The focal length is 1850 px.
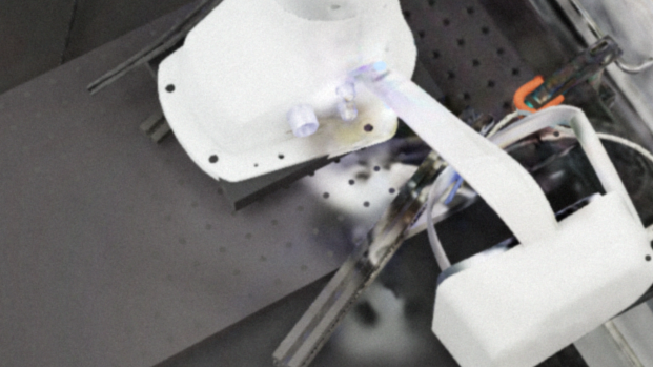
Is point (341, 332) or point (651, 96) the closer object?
point (341, 332)

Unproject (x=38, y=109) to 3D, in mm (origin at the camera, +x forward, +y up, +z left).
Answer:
(1626, 65, 253)

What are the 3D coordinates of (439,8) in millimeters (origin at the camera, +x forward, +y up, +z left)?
(1663, 157, -101)

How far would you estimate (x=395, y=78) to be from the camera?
1.50m

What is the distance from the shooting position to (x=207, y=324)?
1519mm

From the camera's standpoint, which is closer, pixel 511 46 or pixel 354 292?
pixel 354 292

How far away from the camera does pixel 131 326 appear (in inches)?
59.85

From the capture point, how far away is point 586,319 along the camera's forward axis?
4.811 ft

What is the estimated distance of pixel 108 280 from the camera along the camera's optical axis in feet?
5.06

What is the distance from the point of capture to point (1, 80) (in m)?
1.66

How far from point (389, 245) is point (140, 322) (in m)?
0.21

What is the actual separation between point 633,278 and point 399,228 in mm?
199

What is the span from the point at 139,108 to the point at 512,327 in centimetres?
40.6

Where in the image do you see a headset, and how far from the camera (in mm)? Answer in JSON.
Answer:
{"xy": [507, 297], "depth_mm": 1435}

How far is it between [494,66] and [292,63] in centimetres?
22.7

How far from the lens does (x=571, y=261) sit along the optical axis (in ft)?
4.77

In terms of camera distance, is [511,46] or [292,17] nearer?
[292,17]

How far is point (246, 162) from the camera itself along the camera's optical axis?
5.074 feet
